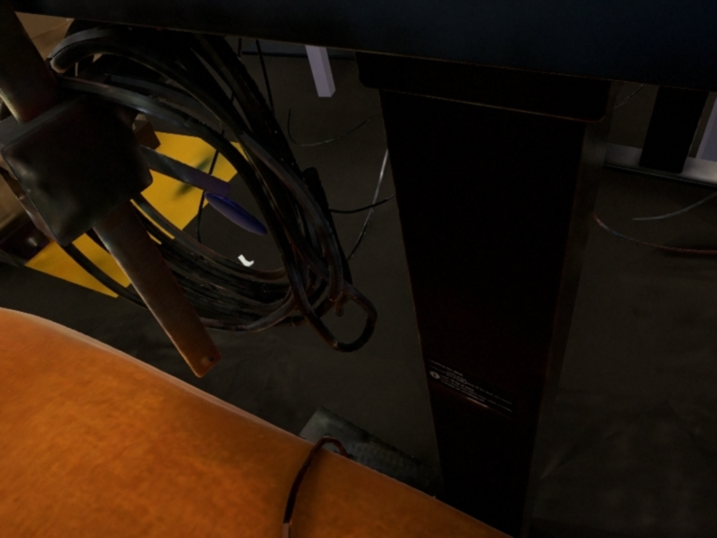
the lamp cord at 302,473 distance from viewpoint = 362 mm
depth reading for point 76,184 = 188 mm
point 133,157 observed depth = 202 mm
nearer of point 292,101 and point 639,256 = point 639,256
